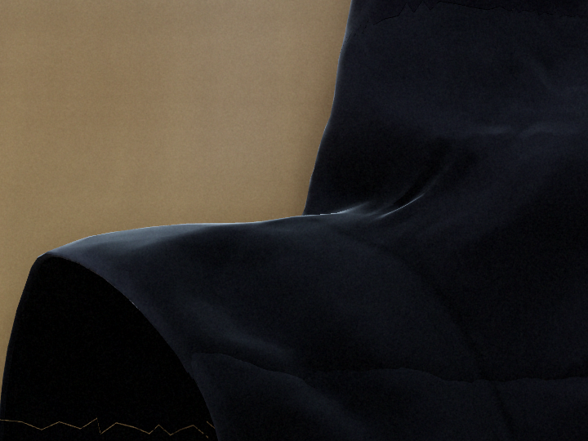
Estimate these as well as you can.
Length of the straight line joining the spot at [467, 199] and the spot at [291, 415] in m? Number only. 0.062
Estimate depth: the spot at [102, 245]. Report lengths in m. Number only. 0.204
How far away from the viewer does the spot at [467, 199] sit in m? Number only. 0.220
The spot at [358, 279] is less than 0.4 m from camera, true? Yep.
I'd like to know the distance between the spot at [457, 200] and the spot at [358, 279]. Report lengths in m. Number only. 0.030
